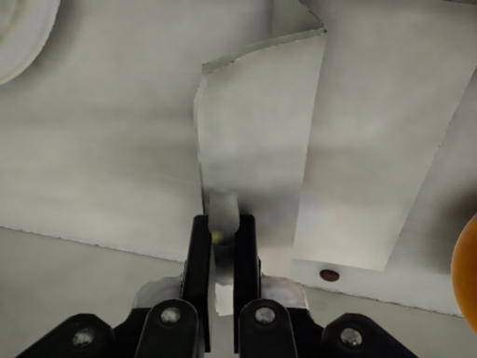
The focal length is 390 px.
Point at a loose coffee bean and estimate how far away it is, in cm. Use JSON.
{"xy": [327, 274], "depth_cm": 20.7}
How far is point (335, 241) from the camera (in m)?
0.189
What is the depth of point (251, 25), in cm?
12.6
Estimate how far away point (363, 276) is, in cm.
20.8
